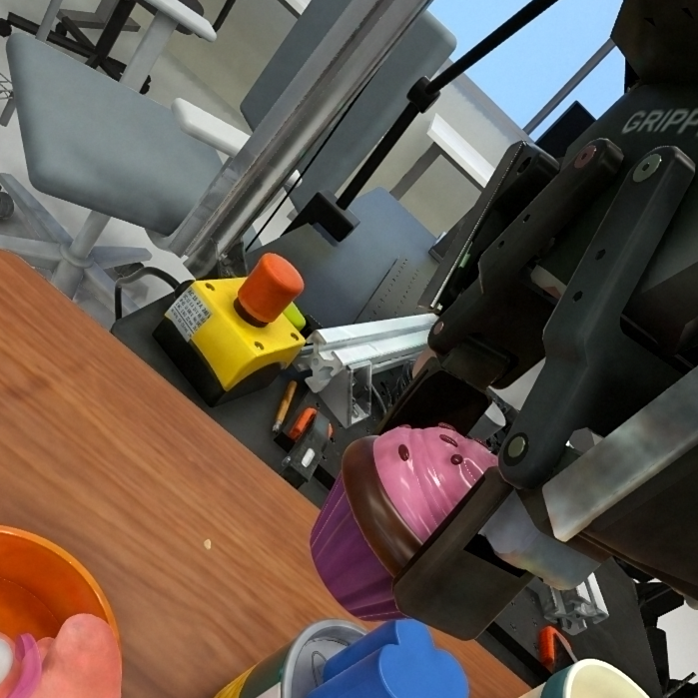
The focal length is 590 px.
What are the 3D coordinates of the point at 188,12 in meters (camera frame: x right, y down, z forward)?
(-0.347, -0.726, 1.267)

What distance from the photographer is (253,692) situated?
0.206 metres

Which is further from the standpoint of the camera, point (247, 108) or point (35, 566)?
point (247, 108)

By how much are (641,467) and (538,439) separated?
0.081 ft

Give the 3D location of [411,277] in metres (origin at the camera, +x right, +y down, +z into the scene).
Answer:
(0.099, -0.113, 0.933)

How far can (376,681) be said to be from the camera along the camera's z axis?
0.592 feet

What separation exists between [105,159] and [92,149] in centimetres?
2.6

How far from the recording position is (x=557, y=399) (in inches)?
4.24

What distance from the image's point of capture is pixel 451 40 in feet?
3.390

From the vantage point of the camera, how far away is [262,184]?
0.483m

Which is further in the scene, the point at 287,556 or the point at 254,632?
the point at 287,556

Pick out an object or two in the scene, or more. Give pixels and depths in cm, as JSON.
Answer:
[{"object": "emergency stop button", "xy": [220, 333], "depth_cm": 40.6}, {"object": "chair", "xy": [99, 126], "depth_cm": 108.2}]

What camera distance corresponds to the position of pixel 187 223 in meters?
0.509

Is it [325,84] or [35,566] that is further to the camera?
[325,84]

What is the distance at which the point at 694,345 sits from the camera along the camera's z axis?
11.2 centimetres

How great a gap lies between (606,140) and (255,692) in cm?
20.1

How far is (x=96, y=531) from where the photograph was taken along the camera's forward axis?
24.9cm
